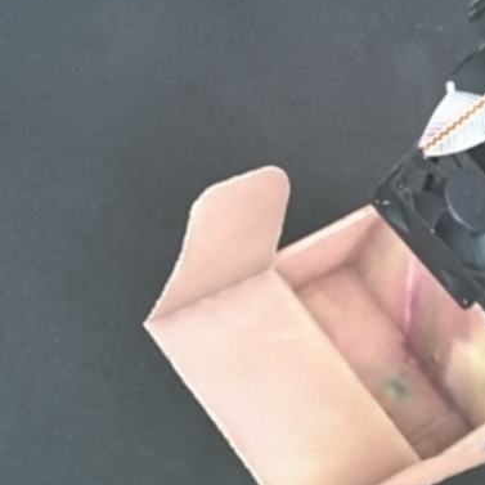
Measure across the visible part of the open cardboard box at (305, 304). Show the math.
Actual span ≈ 22.5 cm
Edge pixels: (217, 182), (435, 483)
Span in pixels = √((435 − 217)² + (483 − 182)²) = 372 px
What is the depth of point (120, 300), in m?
1.417
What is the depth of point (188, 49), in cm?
156.1
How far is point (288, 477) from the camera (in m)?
1.275
